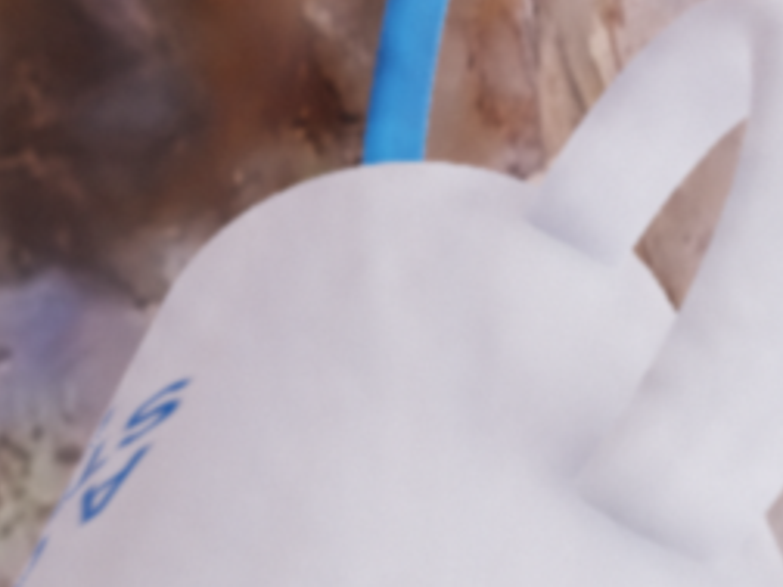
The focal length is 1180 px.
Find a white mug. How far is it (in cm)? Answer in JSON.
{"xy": [327, 473], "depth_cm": 8.9}
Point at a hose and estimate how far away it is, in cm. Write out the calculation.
Pixel: (421, 35)
Edges: (385, 13), (443, 24)
Apparent size = √((443 − 385)² + (24 − 13)²) = 59 px
Actual size ≈ 1.8 cm
Depth = focal length × actual size / apparent size = 1180 × 1.8 / 59 = 36.0 cm
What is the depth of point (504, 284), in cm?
12.4
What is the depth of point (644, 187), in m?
0.14
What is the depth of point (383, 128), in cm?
35.2
